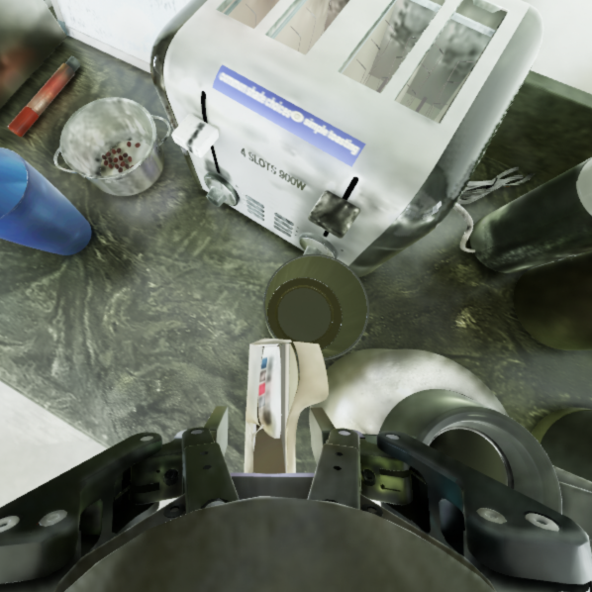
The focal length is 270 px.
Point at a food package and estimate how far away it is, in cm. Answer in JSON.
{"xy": [271, 368], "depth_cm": 16.7}
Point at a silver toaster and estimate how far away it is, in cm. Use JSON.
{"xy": [264, 68], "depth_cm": 20.5}
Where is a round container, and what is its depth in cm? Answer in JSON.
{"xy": [117, 119], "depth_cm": 38.3}
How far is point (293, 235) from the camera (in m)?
0.33
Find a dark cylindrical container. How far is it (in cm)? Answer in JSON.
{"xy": [507, 234], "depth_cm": 31.8}
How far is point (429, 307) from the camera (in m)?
0.35
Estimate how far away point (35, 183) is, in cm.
26.7
